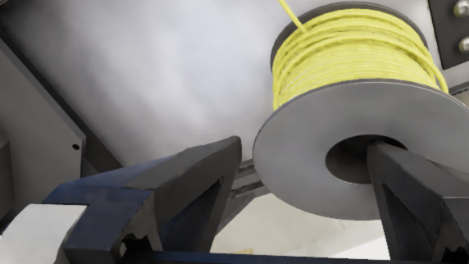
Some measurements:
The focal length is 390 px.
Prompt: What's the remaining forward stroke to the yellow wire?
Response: 7 cm

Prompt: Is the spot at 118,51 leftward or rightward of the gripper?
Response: left

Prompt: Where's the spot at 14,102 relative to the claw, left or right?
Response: left

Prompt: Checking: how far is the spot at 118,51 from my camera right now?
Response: 23 cm

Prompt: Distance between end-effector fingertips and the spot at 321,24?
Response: 8 cm

